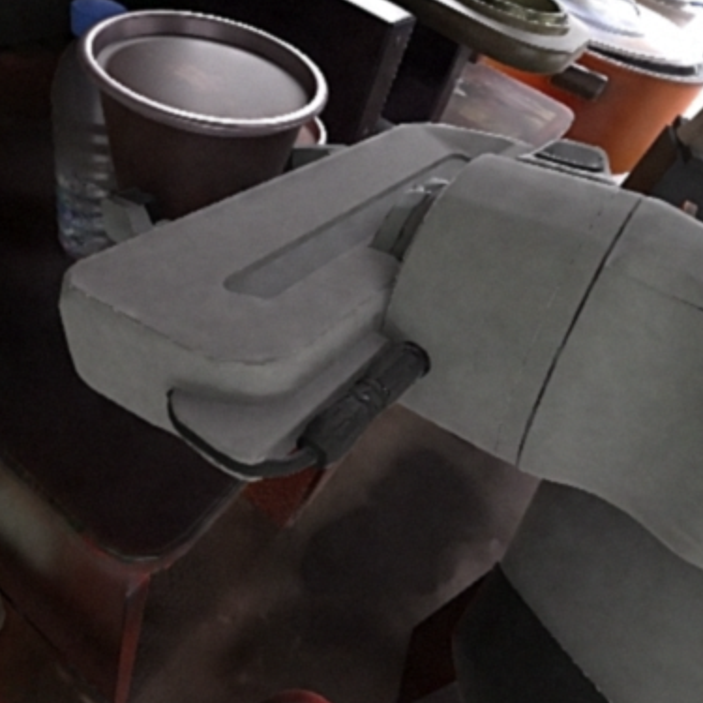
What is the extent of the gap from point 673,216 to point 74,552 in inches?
16.45

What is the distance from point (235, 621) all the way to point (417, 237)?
104.4cm

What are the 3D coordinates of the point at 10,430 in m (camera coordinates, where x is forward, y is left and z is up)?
(0.302, 0.187, -0.041)

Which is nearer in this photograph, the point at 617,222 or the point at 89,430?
the point at 617,222

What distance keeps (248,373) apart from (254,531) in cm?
109.3

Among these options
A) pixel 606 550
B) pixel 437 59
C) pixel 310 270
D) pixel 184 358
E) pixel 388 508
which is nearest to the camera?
pixel 184 358

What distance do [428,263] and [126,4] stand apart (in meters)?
0.533

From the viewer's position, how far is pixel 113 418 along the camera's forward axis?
1.069ft

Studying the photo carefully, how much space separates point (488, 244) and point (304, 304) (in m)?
0.050

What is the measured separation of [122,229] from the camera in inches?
8.07

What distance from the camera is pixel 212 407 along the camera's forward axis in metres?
0.134

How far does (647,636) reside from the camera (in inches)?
7.23

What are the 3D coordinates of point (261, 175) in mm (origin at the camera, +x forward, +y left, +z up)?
(213, 36, 70)

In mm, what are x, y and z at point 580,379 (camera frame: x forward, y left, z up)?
(139, -52, -5)

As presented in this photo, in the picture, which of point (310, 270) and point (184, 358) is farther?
point (310, 270)

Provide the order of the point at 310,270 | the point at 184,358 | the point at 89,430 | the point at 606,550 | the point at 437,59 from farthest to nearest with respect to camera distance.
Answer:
the point at 437,59, the point at 89,430, the point at 606,550, the point at 310,270, the point at 184,358

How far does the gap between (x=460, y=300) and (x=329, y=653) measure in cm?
106.6

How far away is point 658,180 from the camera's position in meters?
0.921

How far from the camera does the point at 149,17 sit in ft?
0.712

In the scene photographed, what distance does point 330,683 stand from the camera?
103.8cm

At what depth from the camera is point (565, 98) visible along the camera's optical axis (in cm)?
105.9

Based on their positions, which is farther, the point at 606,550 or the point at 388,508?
the point at 388,508

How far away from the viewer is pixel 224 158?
195 millimetres
